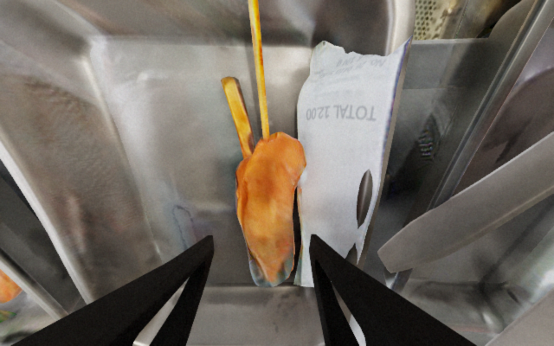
Estimate how far from the lens the skewer seen at <254, 10> is.
Depth: 3 inches.
Can you tell how far the paper slip seen at <353, 113> is from the camera?
Maybe 3 inches.
Is pixel <509, 314> at a shallower depth than pixel <124, 345>?
no
I'm trying to tell which is farther from the camera, pixel <516, 246> or the skewered chicken seen at <278, 177>.
The more distant is pixel <516, 246>.
What distance is there between the skewer seen at <254, 10> and the skewered chicken seen at <278, 177>?
Looks like 3 inches.
Measure how far pixel <551, 331> and the paper slip seen at <353, 113> are from each other.
Around 10 inches, point to point.
Who's farther from the camera here, pixel <551, 331> or pixel <380, 180>?
Pixel <551, 331> is the farther one.
What's the camera's distance to pixel <344, 17>?
Looks like 3 inches.
